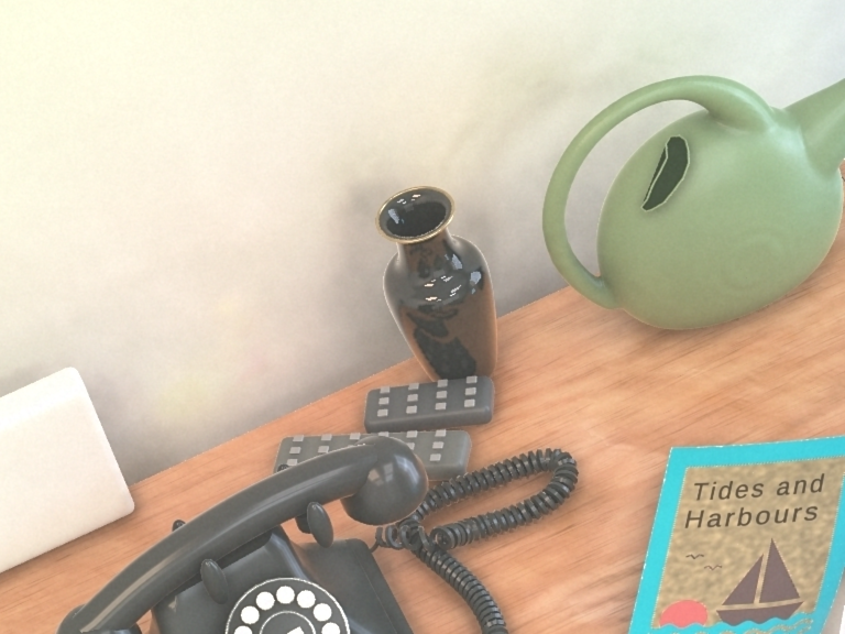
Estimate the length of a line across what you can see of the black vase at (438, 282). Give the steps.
True span ≈ 7.2 cm
Endpoints: (384, 289), (490, 277)
Span in pixels = √((490 - 384)² + (289 - 277)²) = 107 px
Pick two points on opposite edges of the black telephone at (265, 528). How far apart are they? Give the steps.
True span ≈ 24.0 cm
Endpoints: (66, 615), (421, 460)
Span in pixels = √((421 - 66)² + (615 - 460)²) = 387 px
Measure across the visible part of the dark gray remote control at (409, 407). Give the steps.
True span ≈ 8.9 cm
Endpoints: (364, 413), (493, 398)
Span in pixels = √((493 - 364)² + (413 - 398)²) = 130 px
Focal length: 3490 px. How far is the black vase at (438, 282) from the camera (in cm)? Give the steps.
Depth = focal length × true span / span in pixels = 3490 × 7.2 / 107 = 234.8 cm
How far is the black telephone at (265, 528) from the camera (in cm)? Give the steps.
Depth = focal length × true span / span in pixels = 3490 × 24.0 / 387 = 216.4 cm
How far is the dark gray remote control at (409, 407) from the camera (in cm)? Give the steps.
Depth = focal length × true span / span in pixels = 3490 × 8.9 / 130 = 238.9 cm
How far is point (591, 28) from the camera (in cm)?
236.3
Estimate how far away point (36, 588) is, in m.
2.35
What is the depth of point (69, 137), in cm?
226.8
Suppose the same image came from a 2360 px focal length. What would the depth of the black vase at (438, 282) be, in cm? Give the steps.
Depth = focal length × true span / span in pixels = 2360 × 7.2 / 107 = 158.8 cm
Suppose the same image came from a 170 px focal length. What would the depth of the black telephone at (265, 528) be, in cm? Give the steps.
Depth = focal length × true span / span in pixels = 170 × 24.0 / 387 = 10.5 cm
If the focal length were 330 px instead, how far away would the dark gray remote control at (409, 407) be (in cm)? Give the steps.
Depth = focal length × true span / span in pixels = 330 × 8.9 / 130 = 22.6 cm
